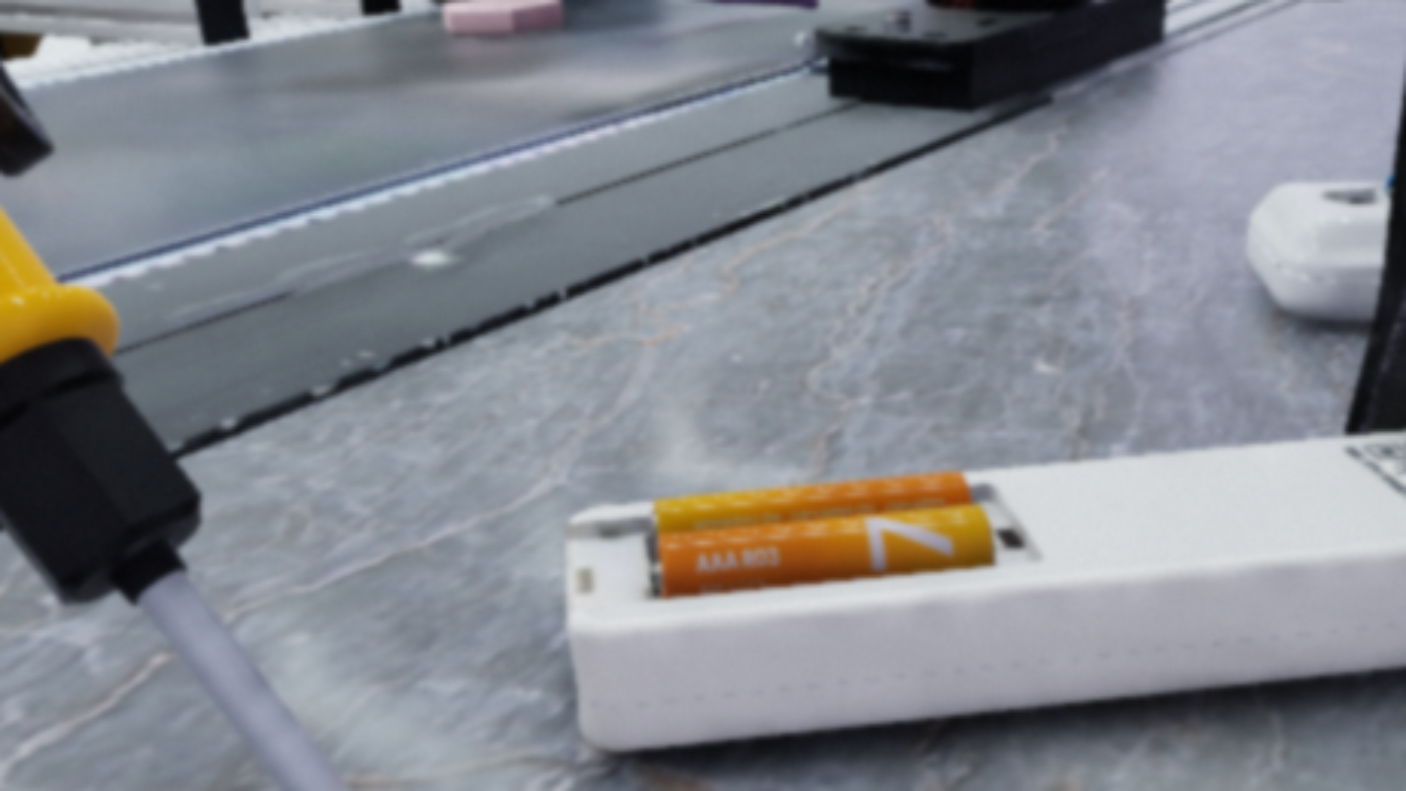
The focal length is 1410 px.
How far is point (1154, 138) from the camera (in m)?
0.478
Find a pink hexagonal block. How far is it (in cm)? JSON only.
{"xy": [512, 16], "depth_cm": 76.8}
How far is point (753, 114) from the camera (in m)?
0.543
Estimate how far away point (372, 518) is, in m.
0.252
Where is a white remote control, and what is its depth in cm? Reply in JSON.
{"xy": [1091, 579], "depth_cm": 17.8}
